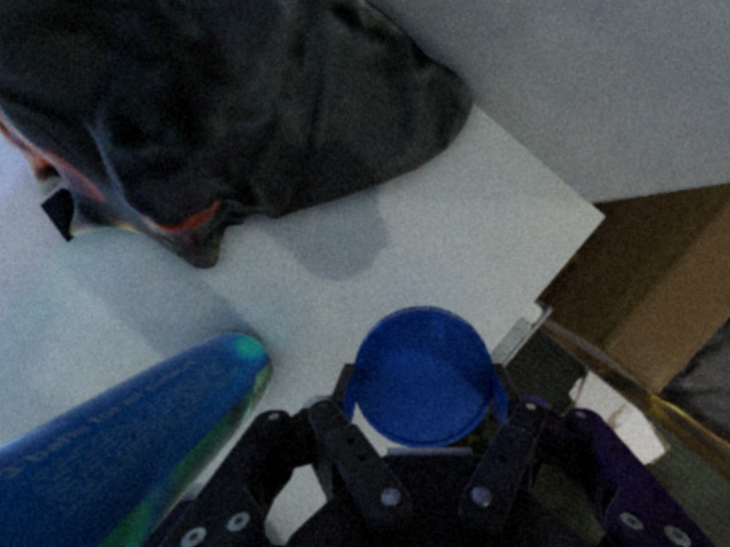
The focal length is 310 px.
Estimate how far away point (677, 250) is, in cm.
37.8
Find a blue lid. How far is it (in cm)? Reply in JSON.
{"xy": [404, 385], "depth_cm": 17.4}
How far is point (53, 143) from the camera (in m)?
0.187
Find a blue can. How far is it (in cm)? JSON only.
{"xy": [4, 510], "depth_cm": 10.2}
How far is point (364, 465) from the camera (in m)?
0.098
